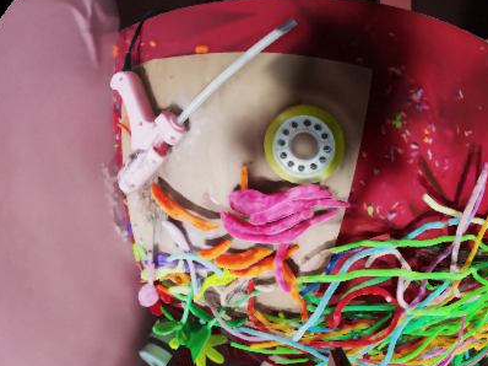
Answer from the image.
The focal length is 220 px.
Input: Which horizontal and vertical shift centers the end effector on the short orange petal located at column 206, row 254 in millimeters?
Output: 62 left, then 36 up
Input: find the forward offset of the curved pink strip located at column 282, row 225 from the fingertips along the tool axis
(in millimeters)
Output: 78
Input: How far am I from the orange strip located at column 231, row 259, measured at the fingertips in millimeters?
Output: 116
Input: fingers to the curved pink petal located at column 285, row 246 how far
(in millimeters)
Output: 100
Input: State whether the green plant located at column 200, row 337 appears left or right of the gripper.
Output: left
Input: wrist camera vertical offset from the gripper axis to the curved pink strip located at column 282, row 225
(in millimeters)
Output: 74 up
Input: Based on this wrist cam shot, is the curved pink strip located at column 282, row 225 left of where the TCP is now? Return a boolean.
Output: false
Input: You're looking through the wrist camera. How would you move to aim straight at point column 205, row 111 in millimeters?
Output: 54 left, then 180 up
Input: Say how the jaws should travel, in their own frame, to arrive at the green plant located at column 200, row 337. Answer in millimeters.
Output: 89 left, then 94 down, then 123 forward
